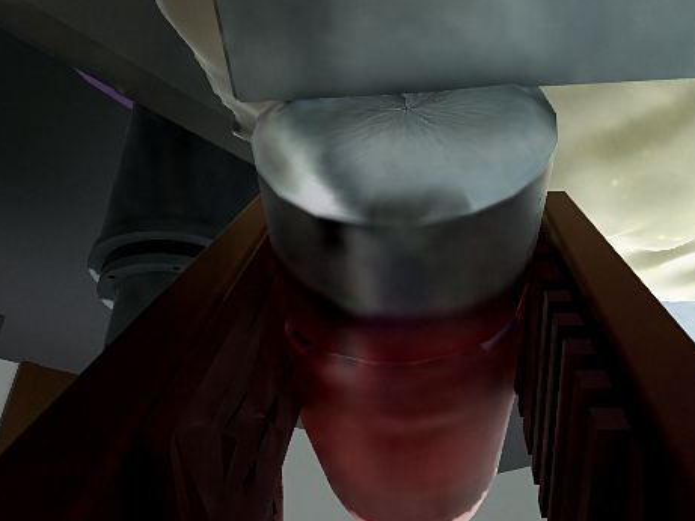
1. Measure the straight-line distance from pixel [127, 350] to pixel [487, 82]. (in meters)
0.033
2. Measure the straight-line distance from pixel [127, 166] to pixel [77, 170]. (in meters)
1.144
3. Measure the straight-line distance from pixel [636, 133] to pixel [541, 241]. (in meters)
0.125
4. Work out how far pixel [636, 133] is from the camera's viewpoint. (in meters)
0.164
5. Does pixel [77, 170] appear closer to the camera than pixel [127, 350] in this picture?
No
6. Tell me which of pixel [127, 166] and pixel [487, 82] is more distant from the lens.
pixel [127, 166]
